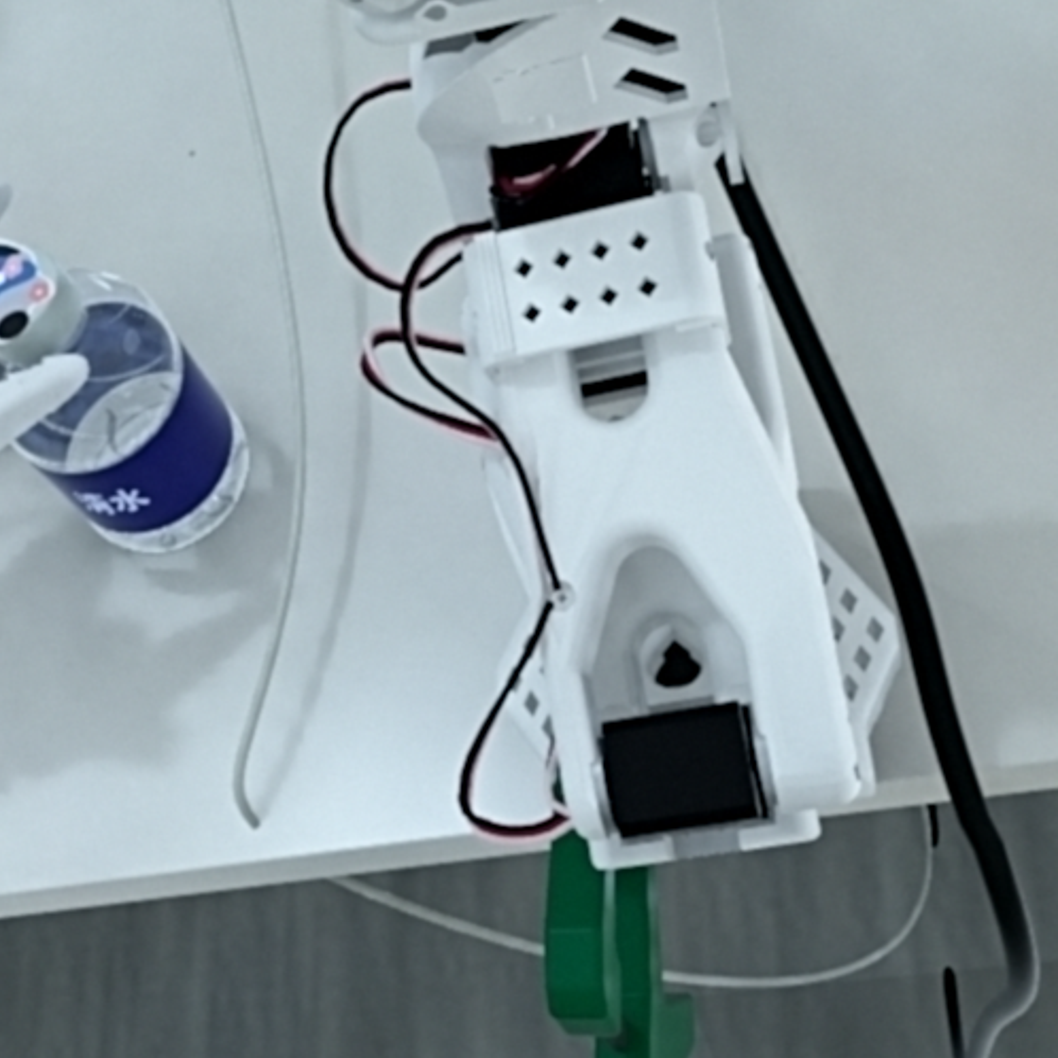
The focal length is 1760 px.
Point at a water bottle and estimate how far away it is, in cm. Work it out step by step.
Location: (156, 411)
Endpoints: (54, 486), (188, 351)
Apparent size = √((188 − 54)² + (486 − 351)²) = 190 px
Physical size ≈ 5.7 cm
Depth = focal length × physical size / apparent size = 1760 × 5.7 / 190 = 52.8 cm
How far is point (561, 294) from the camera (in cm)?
37.3
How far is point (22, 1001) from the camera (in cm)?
132.2
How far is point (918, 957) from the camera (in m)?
1.140
